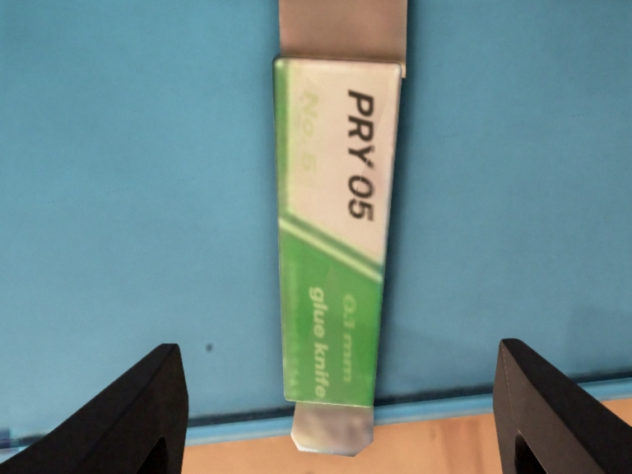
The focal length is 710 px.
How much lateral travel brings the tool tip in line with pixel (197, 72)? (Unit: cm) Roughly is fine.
Left 3cm.

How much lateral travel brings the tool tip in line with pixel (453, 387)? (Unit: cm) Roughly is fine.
Right 3cm.

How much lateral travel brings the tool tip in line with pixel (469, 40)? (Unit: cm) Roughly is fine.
Right 2cm.

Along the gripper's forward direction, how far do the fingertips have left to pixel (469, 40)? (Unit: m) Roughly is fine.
0.04m.

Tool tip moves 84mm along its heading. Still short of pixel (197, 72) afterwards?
No.

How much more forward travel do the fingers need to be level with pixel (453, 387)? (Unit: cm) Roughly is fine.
4cm.

